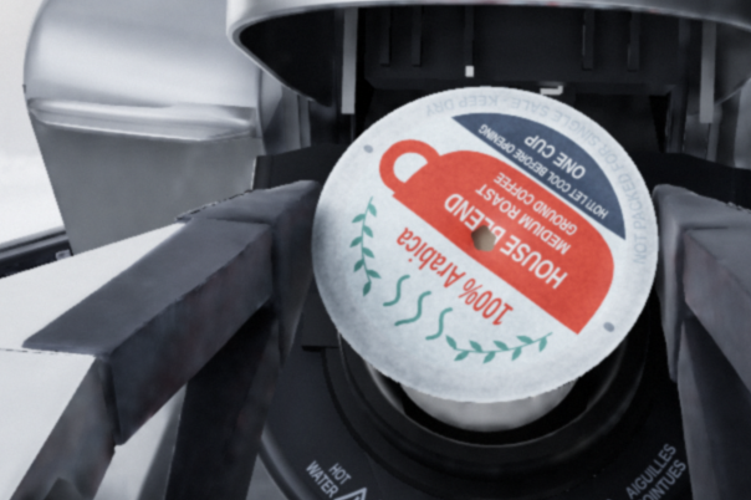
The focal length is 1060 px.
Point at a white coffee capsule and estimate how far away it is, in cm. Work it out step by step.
Location: (443, 285)
Opposite edges: (367, 361), (601, 127)
Apparent span = sqrt((601 - 367)**2 + (361 - 127)**2) = 331 px
True span ~ 5.0 cm
Depth = focal length * true span / apparent span = 1060 * 5.0 / 331 = 16.0 cm
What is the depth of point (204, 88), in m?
0.248
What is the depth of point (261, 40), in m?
0.206
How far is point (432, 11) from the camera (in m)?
0.238
